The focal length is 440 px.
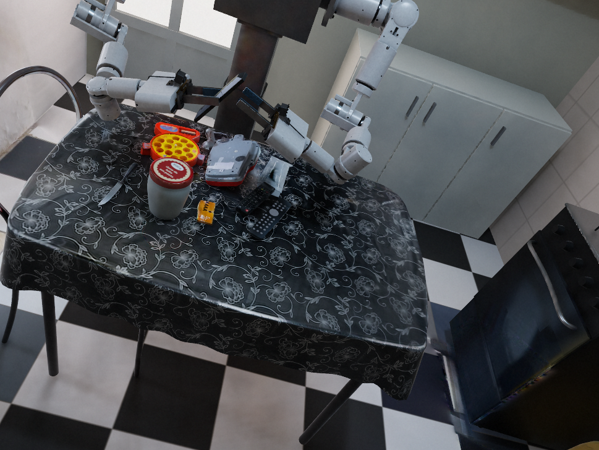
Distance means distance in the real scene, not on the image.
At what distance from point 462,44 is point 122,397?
2.497m

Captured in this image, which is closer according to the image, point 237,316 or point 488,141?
point 237,316

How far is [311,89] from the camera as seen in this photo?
280.1 cm

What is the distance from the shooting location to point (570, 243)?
158.5cm

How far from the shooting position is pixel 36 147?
2167mm

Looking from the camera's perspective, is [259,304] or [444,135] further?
[444,135]

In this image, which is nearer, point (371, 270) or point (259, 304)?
point (259, 304)

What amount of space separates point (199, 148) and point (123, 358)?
835mm

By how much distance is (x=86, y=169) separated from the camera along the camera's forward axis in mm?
1122

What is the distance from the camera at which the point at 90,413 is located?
140.3 centimetres

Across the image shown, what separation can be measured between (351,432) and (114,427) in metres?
0.866

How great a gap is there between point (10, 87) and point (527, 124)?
8.483ft

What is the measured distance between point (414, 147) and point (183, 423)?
6.053ft

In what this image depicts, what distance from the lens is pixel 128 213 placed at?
1.064 meters

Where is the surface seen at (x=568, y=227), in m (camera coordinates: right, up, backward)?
(0.948, -0.010, -1.636)

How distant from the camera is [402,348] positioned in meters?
1.072

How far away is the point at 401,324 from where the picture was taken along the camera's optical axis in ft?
3.654

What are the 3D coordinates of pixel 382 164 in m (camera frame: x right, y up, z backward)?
(0.480, 0.348, -2.603)

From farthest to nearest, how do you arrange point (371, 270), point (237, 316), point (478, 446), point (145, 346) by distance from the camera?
point (478, 446)
point (145, 346)
point (371, 270)
point (237, 316)

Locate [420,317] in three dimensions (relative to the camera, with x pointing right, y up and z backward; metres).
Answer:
(0.307, -0.237, -1.153)

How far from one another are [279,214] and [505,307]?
3.618 feet

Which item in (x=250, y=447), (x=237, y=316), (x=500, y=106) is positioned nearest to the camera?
(x=237, y=316)

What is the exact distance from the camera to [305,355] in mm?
1083
